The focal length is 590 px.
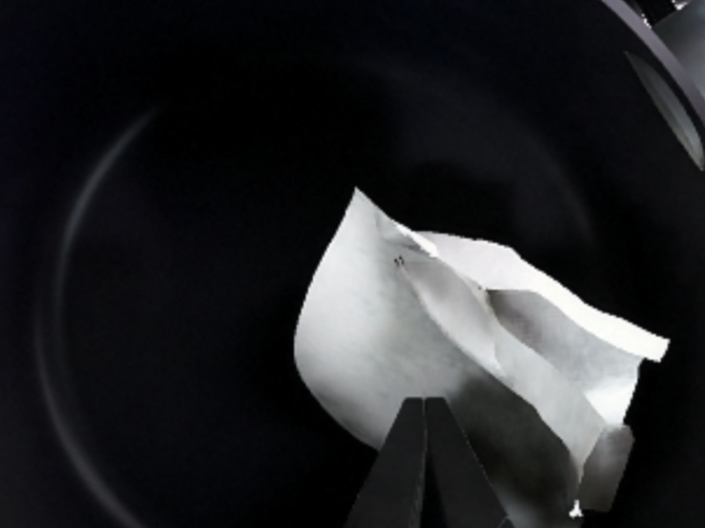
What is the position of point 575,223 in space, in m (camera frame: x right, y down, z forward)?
(0.066, -0.011, 0.165)

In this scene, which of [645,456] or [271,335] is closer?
[645,456]

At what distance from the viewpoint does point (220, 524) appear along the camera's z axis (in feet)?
0.586

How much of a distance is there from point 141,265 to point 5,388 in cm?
6.1

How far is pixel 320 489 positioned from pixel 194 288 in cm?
7.3

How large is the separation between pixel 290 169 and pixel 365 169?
23mm

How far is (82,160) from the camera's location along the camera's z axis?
0.176 meters

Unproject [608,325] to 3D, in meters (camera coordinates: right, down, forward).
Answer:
(0.043, 0.011, 0.093)

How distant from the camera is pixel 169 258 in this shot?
0.179 m

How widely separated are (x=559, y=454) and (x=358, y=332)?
0.173ft

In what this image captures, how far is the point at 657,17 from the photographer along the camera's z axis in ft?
0.582

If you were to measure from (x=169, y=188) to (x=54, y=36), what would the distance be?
0.064 m

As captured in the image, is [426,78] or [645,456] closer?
[645,456]

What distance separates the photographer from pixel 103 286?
18.2 centimetres

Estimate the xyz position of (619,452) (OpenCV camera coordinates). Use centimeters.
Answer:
(6.0, 4.5, 12.2)

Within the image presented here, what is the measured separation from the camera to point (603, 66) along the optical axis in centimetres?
10.7

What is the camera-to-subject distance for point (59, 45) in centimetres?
12.9

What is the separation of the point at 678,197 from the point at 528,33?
5.0cm

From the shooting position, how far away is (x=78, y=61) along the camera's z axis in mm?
140

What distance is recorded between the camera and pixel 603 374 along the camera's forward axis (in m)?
0.103
